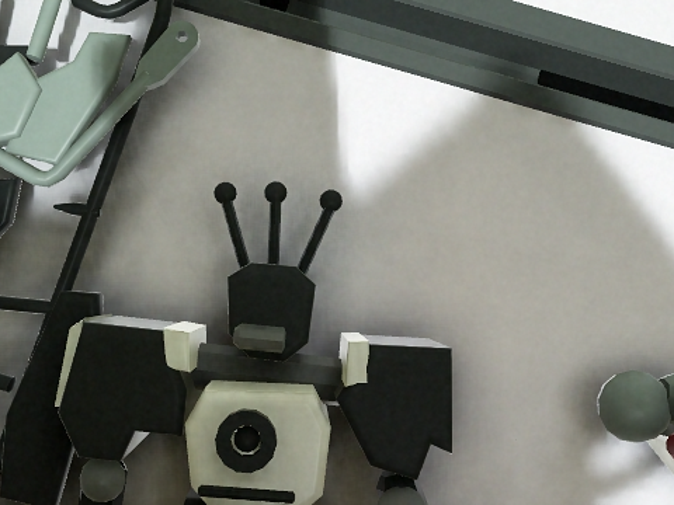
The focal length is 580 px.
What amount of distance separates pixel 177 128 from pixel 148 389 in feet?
0.164

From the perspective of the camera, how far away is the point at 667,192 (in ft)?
0.378

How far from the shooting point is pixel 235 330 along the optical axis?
0.294 ft

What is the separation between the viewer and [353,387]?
0.291 ft

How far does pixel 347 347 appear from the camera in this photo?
0.296 feet

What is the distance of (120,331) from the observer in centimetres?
8.7

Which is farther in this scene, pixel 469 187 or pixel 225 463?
pixel 469 187

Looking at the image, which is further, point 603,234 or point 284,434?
point 603,234

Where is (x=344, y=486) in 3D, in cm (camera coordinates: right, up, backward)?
(0.1, -4.4, -10.9)

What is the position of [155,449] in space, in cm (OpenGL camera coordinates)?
(-3.4, -3.7, -10.7)

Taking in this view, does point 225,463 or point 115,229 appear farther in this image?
point 115,229

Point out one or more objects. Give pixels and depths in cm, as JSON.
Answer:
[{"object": "black runner", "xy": [23, 441], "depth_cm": 9.6}]

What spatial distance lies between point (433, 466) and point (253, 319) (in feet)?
0.156

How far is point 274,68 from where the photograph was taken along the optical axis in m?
0.111

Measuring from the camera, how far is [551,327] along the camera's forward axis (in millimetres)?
113

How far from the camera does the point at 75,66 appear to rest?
93mm

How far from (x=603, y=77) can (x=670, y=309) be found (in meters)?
0.047

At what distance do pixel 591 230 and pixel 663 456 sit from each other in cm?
4.3
